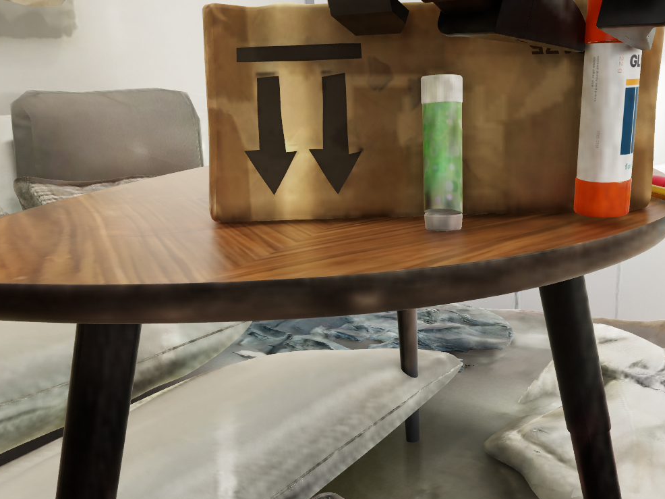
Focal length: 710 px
the green tube at <446, 163> span across - 1.8 centimeters
required jaw opening for the glue stick at <618, 86> - 2.5 centimeters
the green tube at <446, 163> end-to-end length - 5.0 centimeters
range the glue stick at <618, 86> to the yellow pencil at <657, 190> - 10.1 centimeters
length estimate for the glue stick at <618, 86> - 7.8 centimeters
